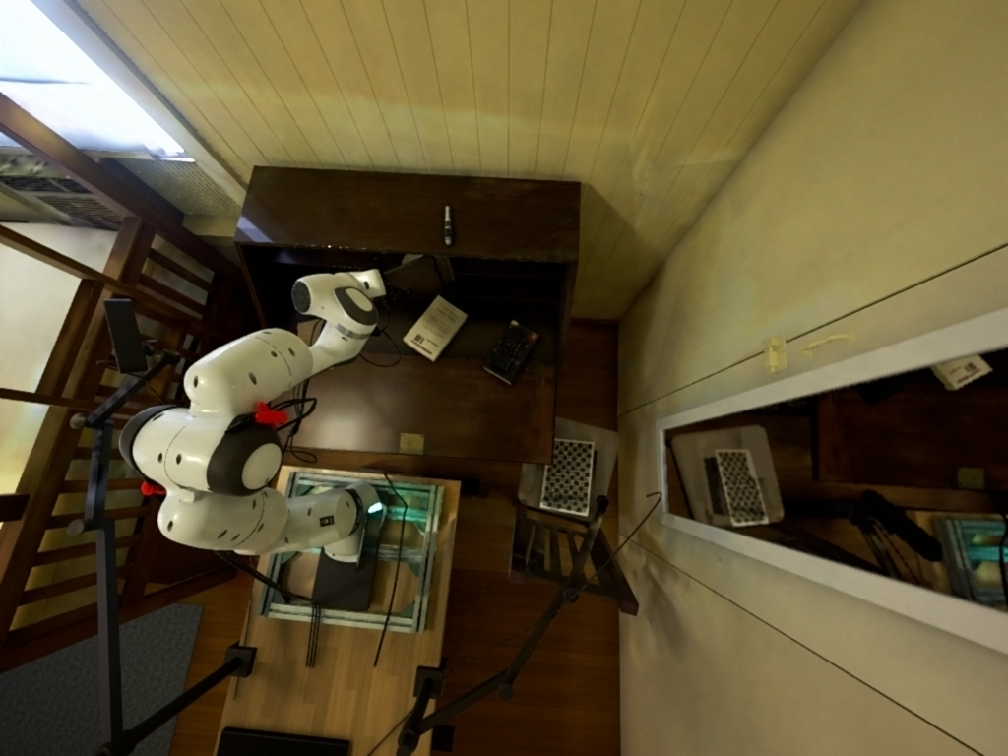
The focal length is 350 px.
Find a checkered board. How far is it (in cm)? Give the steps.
Position in the image: (567, 483)
Edge pixels: (564, 511), (571, 440)
Size in pixels = sqrt((571 - 564)^2 + (511 - 440)^2) = 71 px
Actual size: about 27.7 cm
Distance from the camera = focal length * actual size / size in pixels = 350 * 27.7 / 71 = 136.5 cm
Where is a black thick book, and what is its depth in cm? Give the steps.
Position in the image: (528, 345)
Edge pixels: (496, 375), (526, 327)
Size in pixels = sqrt((526 - 496)^2 + (375 - 327)^2) = 57 px
Actual size: about 19.5 cm
Distance from the camera = focal length * actual size / size in pixels = 350 * 19.5 / 57 = 119.7 cm
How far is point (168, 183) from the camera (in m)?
1.31
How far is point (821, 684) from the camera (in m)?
0.64
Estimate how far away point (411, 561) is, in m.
1.08
